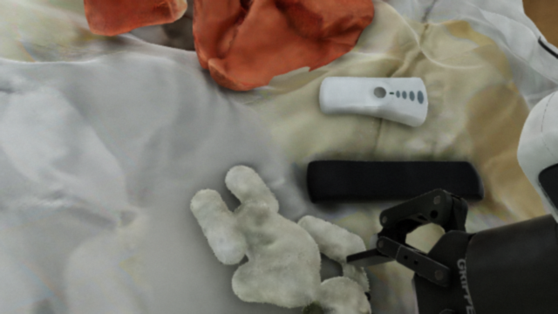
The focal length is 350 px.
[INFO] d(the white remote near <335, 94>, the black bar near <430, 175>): 14.6 centimeters
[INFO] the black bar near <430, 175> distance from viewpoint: 40.0 centimeters
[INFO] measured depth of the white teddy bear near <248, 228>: 29.9 centimeters
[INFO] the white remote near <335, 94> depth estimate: 41.9 centimeters
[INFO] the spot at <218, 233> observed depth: 28.8 centimeters
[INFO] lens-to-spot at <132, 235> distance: 31.5 centimeters
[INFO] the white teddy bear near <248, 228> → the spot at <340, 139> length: 17.7 centimeters
